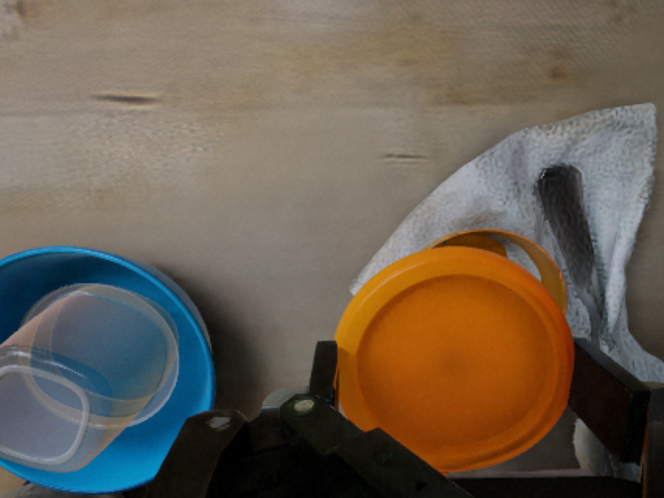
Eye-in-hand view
Looking through the camera, the surface at (590, 389) is about 5.3 inches away.
The utensil @ (557, 210) is more remote from the camera than the surface at (442, 371) by 2.6 inches.
The depth of the clear cup @ (73, 361) is 7.0 inches.
Measured from the camera, the closer of the surface at (534, 67) and the surface at (254, 497) is the surface at (254, 497).
The estimated distance from the utensil @ (557, 210) to the surface at (534, 67) is 2.7 inches.
The distance from the surface at (254, 497) to the clear cup @ (73, 361) is 4.3 inches.
